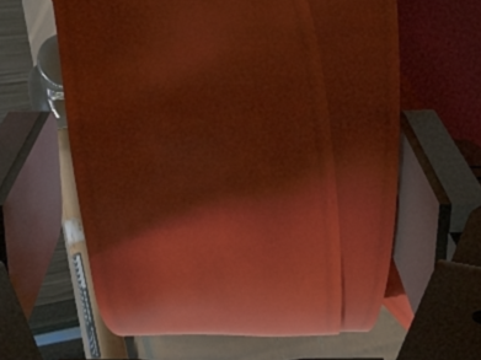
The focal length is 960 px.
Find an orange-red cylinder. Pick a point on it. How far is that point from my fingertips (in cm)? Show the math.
Where the fingertips would meet: pixel (222, 172), depth ≈ 15.6 cm
Orange-red cylinder: pixel (217, 95), depth ≈ 14.3 cm
Forward = object depth − fingertip depth = 14.3 − 15.6 = -1.3 cm
Right of the fingertips ≈ -0.1 cm
Down from the fingertips ≈ -1.2 cm
Straight-line distance = √(forward² + right² + down²) = √((-1.3)² + (-0.1)² + (-1.2)²) = 1.8 cm
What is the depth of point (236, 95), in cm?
14.3
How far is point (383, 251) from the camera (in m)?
0.15
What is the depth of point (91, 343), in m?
0.67
